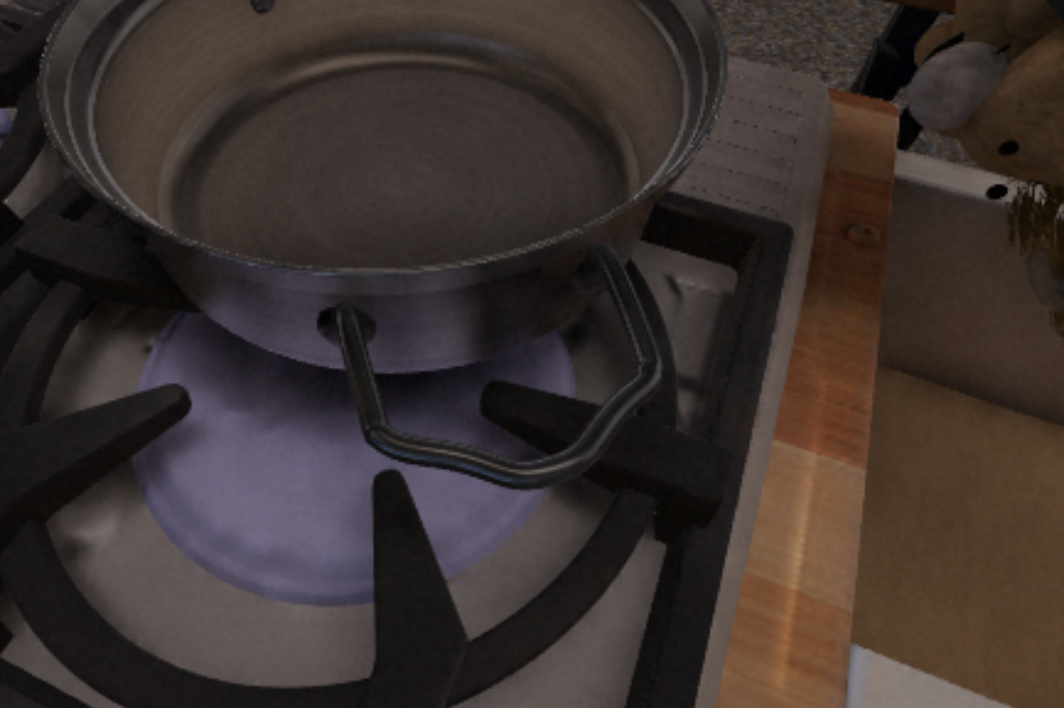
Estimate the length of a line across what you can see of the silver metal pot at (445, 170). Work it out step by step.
Actual span ≈ 8.6 cm
Edge pixels: (39, 83), (648, 219)
Span in the image = sqrt((648 - 39)^2 + (219 - 83)^2) = 624 px
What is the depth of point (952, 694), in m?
0.103
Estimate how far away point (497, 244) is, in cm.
11.2
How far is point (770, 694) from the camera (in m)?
0.103
